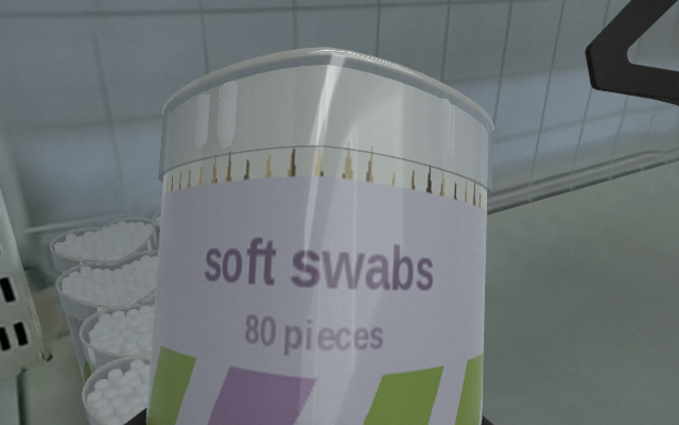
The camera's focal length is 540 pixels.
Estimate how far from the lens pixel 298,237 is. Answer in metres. 0.068 metres.
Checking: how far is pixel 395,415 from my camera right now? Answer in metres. 0.071 metres.
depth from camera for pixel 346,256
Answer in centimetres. 6.8 centimetres.
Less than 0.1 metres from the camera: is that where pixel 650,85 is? No.
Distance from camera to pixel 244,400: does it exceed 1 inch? Yes.
